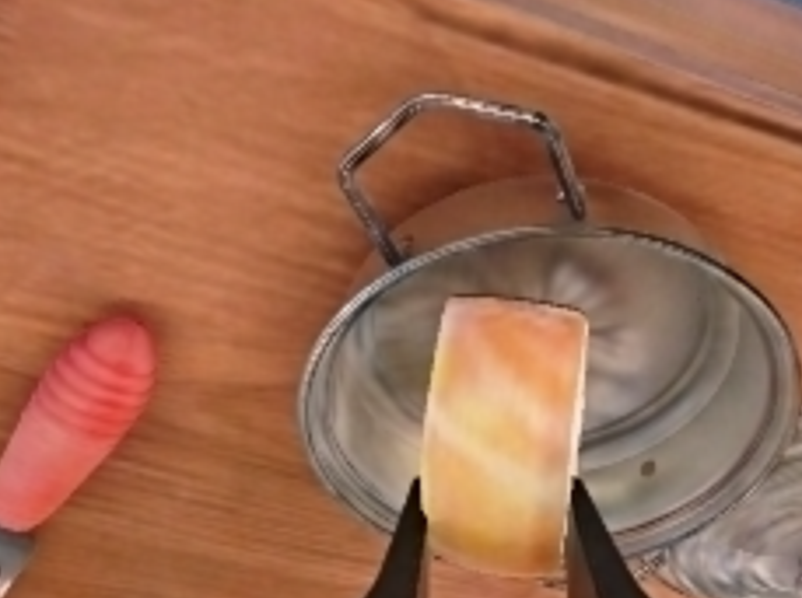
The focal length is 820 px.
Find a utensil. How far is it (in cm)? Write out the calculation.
Location: (68, 435)
Endpoints: (10, 441), (74, 489)
Span in pixels = √((74 - 10)² + (489 - 441)²) = 80 px
Actual span ≈ 1.9 cm
Distance from the camera = focal length · actual span / span in pixels = 820 · 1.9 / 80 = 19.5 cm
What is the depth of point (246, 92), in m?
0.155
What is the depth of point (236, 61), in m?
0.151
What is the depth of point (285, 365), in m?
0.197
